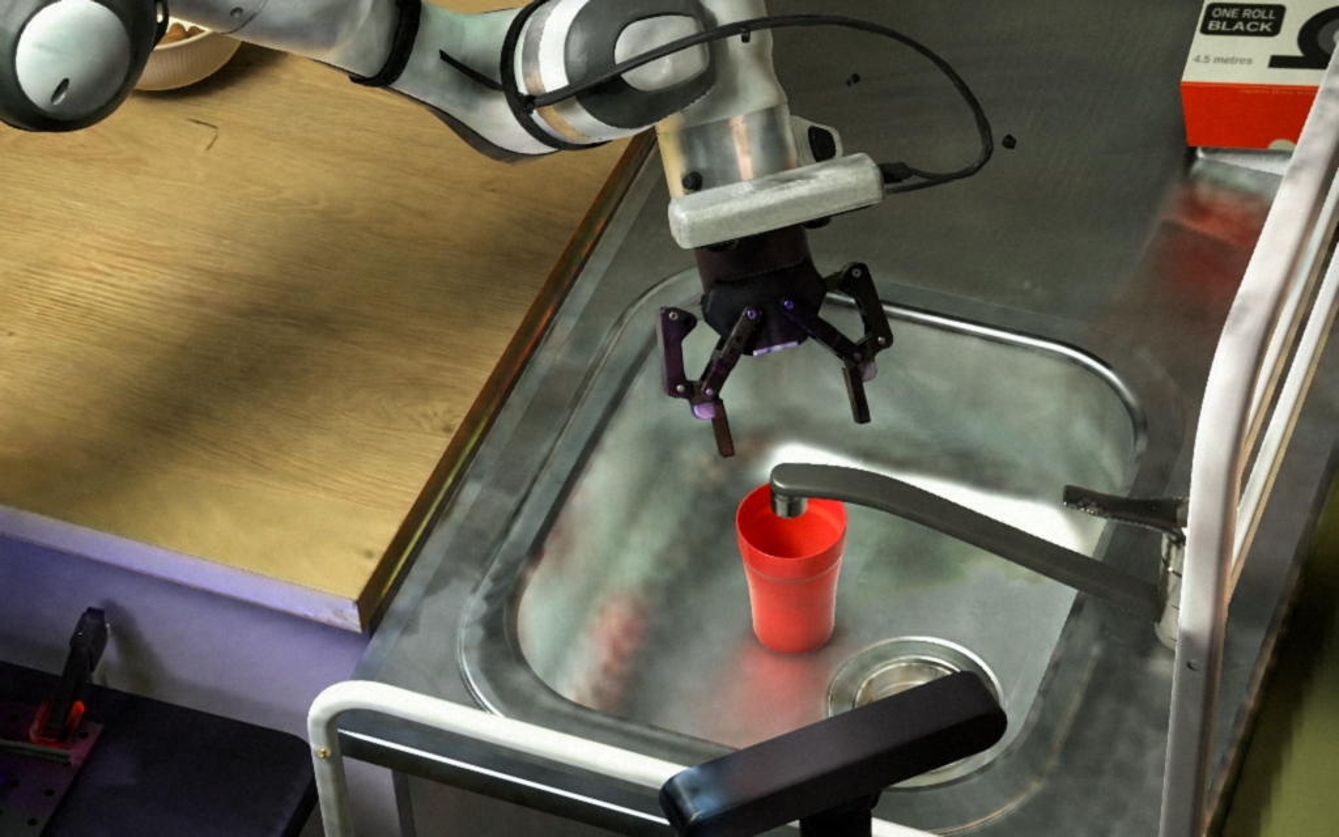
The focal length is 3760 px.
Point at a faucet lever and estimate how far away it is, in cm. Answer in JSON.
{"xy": [1160, 513], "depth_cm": 227.9}
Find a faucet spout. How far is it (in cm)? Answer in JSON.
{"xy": [885, 495], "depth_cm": 227.7}
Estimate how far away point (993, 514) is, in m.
2.624
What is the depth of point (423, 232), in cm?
263.0
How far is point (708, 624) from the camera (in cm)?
257.3
